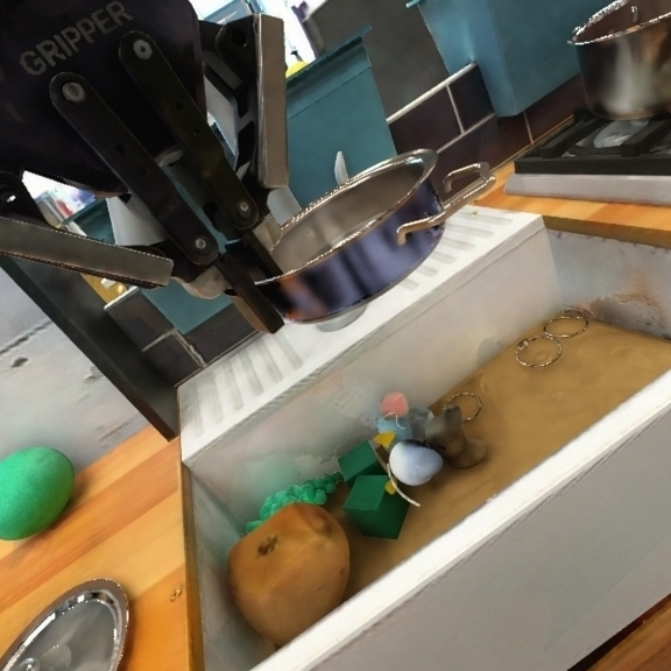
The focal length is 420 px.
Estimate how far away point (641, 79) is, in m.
0.26
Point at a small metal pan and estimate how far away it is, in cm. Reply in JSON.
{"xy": [364, 246], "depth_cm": 14.9}
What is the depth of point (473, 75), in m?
0.38
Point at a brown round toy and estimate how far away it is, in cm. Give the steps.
Pixel: (280, 598)
Edges: (240, 609), (343, 532)
Span in the image = sqrt((343 - 240)^2 + (609 - 532)^2) = 129 px
Real span ≈ 7.0 cm
Depth = focal length * real span / span in the image = 420 * 7.0 / 129 = 22.8 cm
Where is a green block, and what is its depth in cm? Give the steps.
Pixel: (368, 499)
Edges: (365, 535), (387, 475)
Span in the image = sqrt((387 - 365)^2 + (535 - 475)^2) = 64 px
Real span ≈ 4.6 cm
Depth = focal length * real span / span in the image = 420 * 4.6 / 64 = 30.2 cm
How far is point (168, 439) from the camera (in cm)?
33.4
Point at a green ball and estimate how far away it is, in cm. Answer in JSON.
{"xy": [35, 492], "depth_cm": 30.6}
